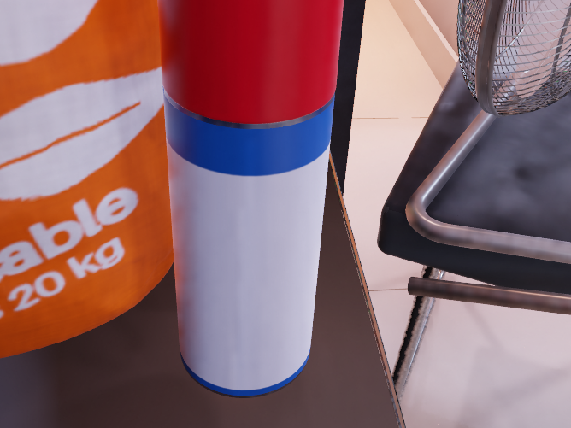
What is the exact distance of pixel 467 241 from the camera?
0.638 meters

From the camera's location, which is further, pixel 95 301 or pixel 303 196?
pixel 95 301

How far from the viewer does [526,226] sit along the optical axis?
69.0 cm

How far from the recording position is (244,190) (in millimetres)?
249

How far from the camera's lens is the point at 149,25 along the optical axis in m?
0.280

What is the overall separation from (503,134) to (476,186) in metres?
0.123

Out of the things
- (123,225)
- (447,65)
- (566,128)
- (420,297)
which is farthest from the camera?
(447,65)

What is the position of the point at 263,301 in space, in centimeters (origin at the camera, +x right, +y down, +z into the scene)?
(-0.9, 3.4, 28.3)

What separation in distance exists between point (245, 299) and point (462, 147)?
53.5 centimetres

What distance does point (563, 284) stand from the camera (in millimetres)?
674

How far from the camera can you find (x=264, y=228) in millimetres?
261

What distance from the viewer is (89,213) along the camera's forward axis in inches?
11.74

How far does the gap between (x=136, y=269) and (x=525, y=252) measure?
40.5cm

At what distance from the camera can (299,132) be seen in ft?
0.792

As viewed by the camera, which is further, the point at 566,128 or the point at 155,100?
the point at 566,128

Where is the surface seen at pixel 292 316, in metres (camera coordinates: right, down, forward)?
(0.003, 0.042, 0.298)

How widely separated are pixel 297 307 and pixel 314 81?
0.104m
